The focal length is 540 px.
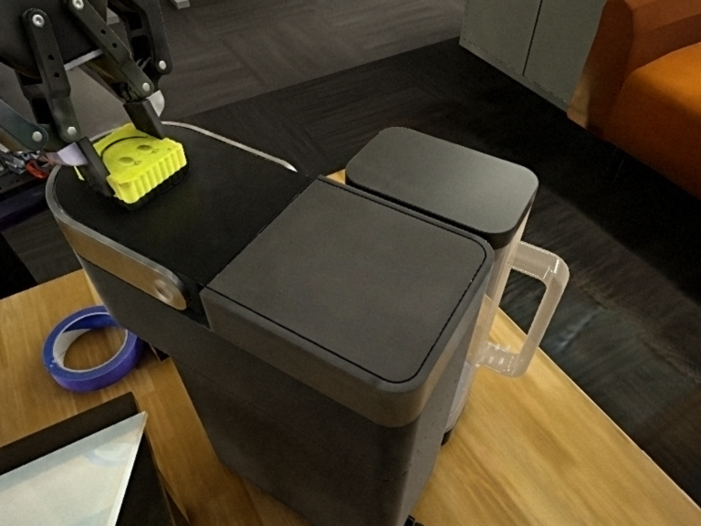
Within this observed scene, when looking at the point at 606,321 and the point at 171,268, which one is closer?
the point at 171,268

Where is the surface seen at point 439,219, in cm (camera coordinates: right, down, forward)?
(5.6, -2.7, 33.5)

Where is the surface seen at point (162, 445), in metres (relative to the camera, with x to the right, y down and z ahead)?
(-0.195, 0.188, 0.553)

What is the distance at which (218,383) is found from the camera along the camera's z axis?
1.228 feet

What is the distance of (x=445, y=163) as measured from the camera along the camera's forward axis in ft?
1.211

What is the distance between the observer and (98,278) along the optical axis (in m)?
0.365

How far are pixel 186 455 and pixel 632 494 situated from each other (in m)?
0.443

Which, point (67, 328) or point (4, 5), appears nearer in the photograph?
point (4, 5)

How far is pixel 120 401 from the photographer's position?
1.216ft

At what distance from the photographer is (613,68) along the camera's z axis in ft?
5.677

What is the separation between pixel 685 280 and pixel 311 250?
1727 millimetres

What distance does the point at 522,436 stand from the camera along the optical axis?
558 mm

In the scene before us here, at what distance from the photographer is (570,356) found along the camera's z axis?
1.484 metres

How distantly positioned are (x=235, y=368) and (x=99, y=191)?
14.0 centimetres

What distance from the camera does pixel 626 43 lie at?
1.659 metres
